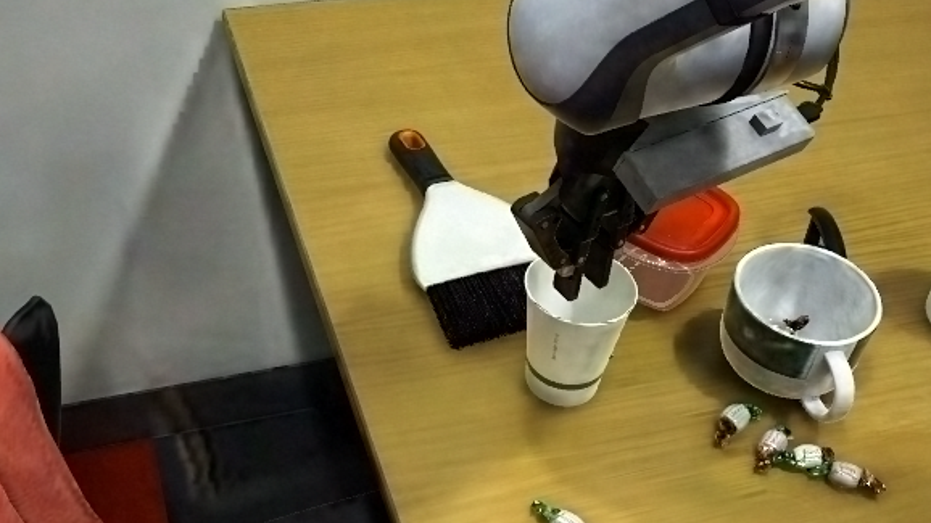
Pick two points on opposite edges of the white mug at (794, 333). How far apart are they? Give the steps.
Actual span ≈ 13.4 cm
Edges: (774, 394), (823, 248)
Span in the image = √((823 - 774)² + (394 - 248)²) = 154 px
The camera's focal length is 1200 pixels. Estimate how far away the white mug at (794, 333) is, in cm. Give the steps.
Distance = focal length × actual span / span in the image = 1200 × 13.4 / 154 = 104.4 cm
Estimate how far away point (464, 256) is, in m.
1.073
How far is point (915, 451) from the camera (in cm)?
97.4
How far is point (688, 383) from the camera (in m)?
1.011
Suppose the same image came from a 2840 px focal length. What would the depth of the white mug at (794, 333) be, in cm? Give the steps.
Distance = focal length × actual span / span in the image = 2840 × 13.4 / 154 = 247.1 cm
